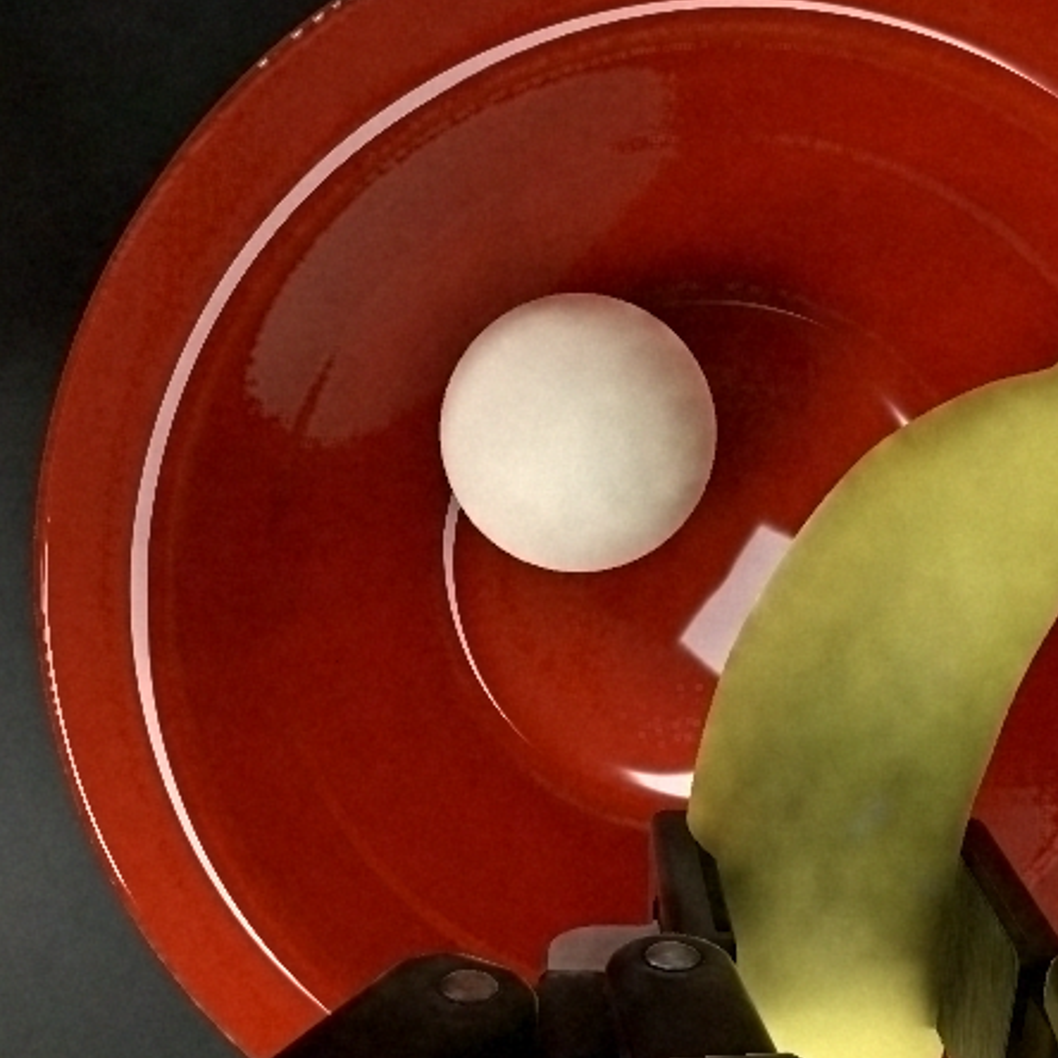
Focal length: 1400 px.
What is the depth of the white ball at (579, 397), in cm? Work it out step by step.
Actual size ≈ 3.8 cm
Edges: (579, 293), (579, 571)
Size in pixels = 571 - 293 = 278 px
Distance from the camera = focal length × actual size / size in pixels = 1400 × 3.8 / 278 = 19.1 cm
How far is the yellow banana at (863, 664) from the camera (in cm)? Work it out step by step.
Actual size ≈ 2.9 cm
Edges: (746, 618), (1002, 720)
Size in pixels = √((1002 - 746)² + (720 - 618)²) = 276 px
Distance from the camera = focal length × actual size / size in pixels = 1400 × 2.9 / 276 = 14.7 cm
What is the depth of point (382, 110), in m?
0.166
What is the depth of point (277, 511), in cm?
19.4
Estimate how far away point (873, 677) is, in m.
0.141
